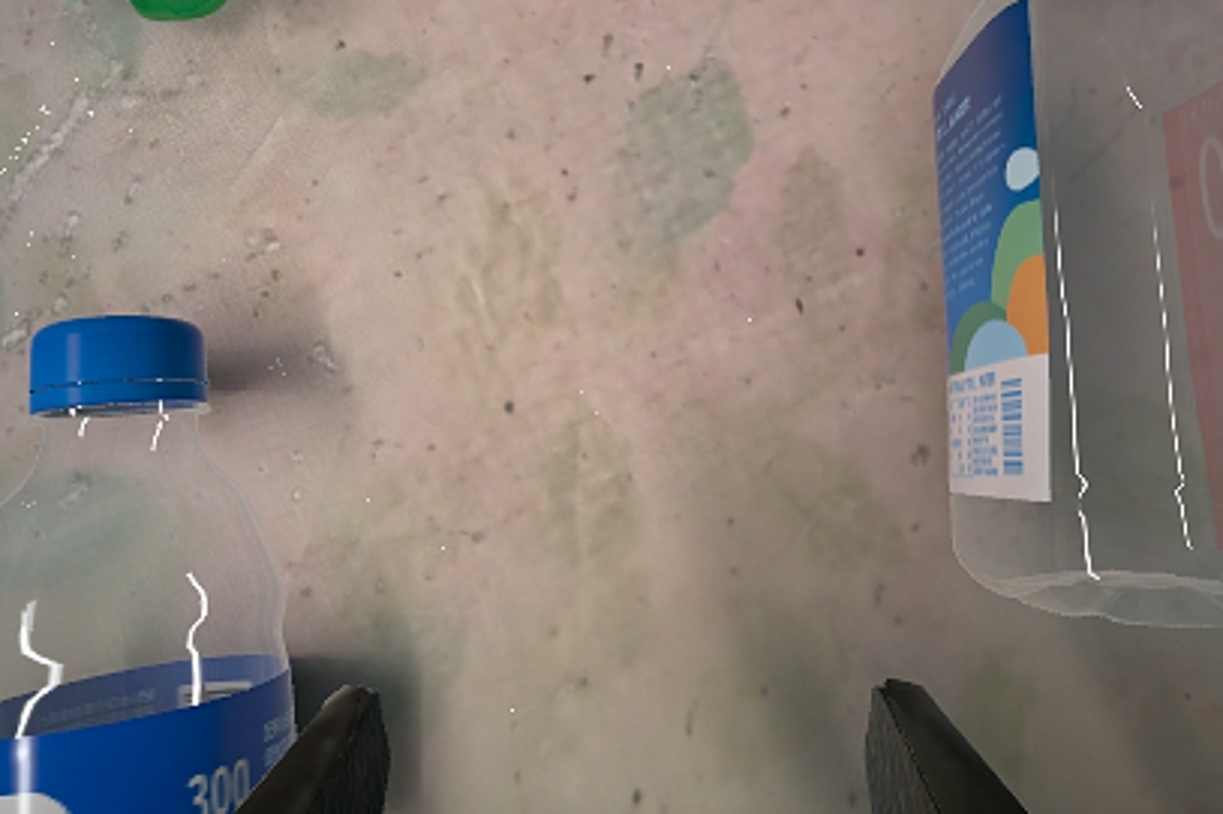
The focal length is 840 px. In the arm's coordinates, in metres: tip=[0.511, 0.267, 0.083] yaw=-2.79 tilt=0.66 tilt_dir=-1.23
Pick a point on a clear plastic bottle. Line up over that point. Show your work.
Clear plastic bottle: pixel (1194, 115)
Going straight down, the gripper lands at: (628, 589)
Gap right in the picture ≈ 0.097 m
Gap up in the picture ≈ 0.084 m
Picture right, in the arm's axes = (cos(yaw), sin(yaw)) = (cos(-2.79), sin(-2.79)) = (-0.939, -0.344)
Picture up, in the arm's axes = (-sin(yaw), cos(yaw)) = (0.344, -0.939)
Move = gap right × picture right + gap up × picture up = 0.097 × (-0.939, -0.344) + 0.084 × (0.344, -0.939) = (-0.062, -0.112) m
Goal = tip + move = (0.511, 0.267) + (-0.062, -0.112) = (0.449, 0.155) m
Length of the move = √((-0.062)² + (-0.112)²) = 0.128 m
Lined up already (within 0.02 m)? 0.128 ≥ 0.02, so no
